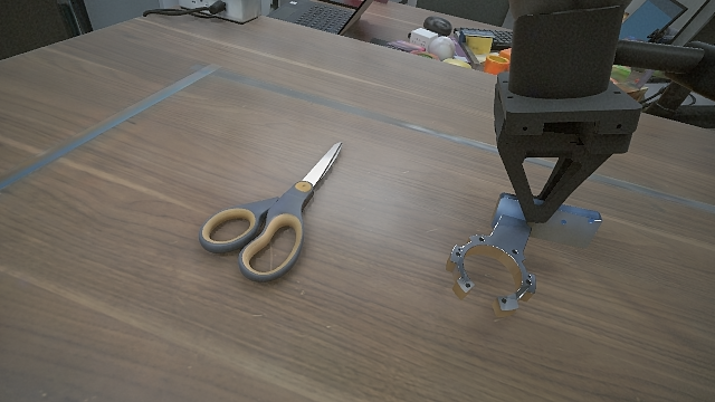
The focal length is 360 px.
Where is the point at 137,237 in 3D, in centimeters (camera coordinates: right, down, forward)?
(-17.8, 2.9, 29.1)

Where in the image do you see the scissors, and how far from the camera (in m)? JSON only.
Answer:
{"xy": [276, 218], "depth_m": 0.309}

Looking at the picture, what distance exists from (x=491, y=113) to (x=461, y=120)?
2.44 inches

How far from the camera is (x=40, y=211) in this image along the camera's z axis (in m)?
0.296

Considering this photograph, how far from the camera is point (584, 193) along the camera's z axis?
1.386 ft

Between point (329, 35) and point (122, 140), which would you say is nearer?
point (122, 140)

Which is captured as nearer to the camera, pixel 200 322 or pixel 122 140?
pixel 200 322

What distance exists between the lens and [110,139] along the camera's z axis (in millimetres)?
377

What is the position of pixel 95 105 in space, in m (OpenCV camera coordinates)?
(-0.305, -0.111, 0.418)

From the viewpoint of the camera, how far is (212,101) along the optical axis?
460 millimetres

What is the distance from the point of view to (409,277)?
0.979ft

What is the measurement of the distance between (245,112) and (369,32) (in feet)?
2.346

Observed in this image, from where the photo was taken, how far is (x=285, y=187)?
35.9cm

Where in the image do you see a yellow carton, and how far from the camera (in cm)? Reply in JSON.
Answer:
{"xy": [483, 41], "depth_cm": 98.6}

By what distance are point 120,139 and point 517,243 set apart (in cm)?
39.8

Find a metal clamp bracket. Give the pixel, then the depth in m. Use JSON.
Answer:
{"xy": [515, 240], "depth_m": 0.266}

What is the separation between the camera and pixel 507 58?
89.3cm

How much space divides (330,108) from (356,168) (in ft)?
0.428

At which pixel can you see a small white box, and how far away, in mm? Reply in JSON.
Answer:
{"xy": [422, 36], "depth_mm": 903}

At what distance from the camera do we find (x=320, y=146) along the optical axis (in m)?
0.419

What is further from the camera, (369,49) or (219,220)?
(369,49)
